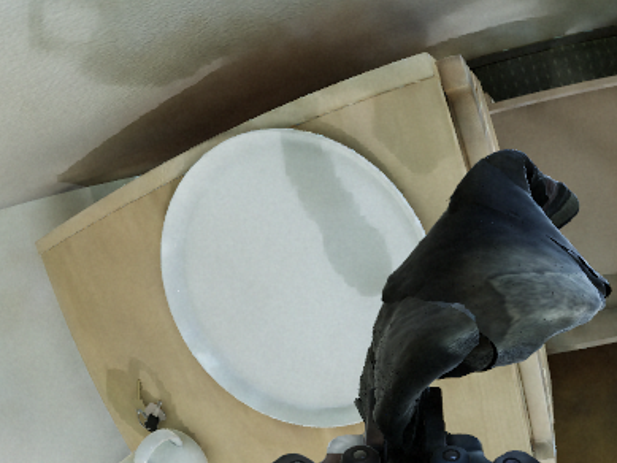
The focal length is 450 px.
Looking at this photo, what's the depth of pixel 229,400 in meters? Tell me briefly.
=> Looks like 0.459 m.
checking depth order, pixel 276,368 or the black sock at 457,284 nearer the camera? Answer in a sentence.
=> The black sock at 457,284 sits closer.
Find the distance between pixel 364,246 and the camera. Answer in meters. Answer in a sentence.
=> It's 0.345 m away.
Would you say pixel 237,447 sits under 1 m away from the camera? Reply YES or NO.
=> YES
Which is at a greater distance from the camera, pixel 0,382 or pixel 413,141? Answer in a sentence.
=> Pixel 0,382 is deeper.
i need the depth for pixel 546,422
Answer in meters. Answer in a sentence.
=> It's about 0.349 m away.
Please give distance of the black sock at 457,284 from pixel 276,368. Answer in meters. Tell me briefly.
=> 0.309 m or so.
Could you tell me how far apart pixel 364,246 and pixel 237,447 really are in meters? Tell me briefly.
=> Looks like 0.296 m.
